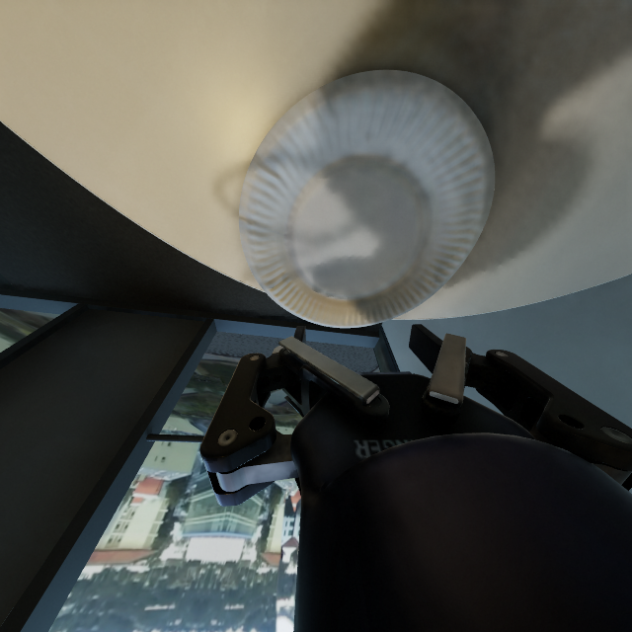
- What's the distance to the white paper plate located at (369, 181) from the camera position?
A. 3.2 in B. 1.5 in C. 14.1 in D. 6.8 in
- D
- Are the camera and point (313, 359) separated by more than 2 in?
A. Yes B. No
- A
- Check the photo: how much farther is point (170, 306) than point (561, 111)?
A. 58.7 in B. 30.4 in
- A
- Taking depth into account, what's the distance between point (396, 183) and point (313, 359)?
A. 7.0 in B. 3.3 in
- A
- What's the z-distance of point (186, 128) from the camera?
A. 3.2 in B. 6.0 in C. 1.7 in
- B
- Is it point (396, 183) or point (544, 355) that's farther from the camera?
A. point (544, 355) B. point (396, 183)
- A
